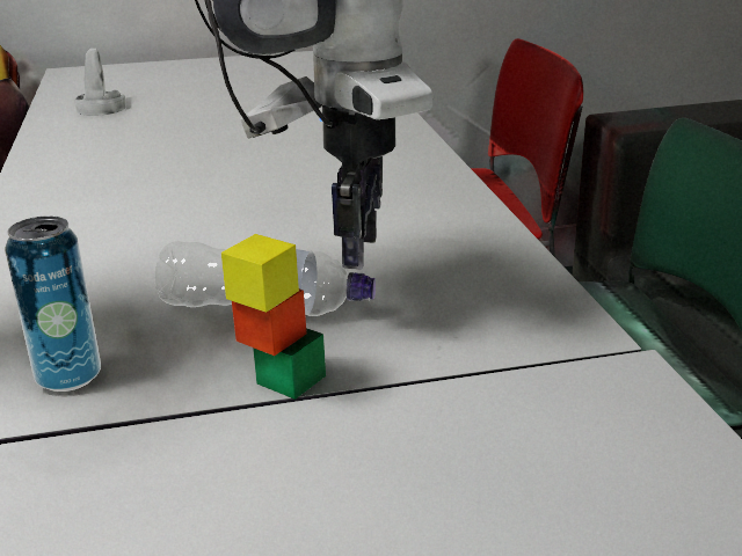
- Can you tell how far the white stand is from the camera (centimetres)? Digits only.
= 174.9
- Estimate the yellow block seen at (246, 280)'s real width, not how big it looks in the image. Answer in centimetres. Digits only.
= 6.9
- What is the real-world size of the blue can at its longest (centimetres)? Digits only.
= 17.3
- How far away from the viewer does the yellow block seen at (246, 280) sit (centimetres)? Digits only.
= 81.1
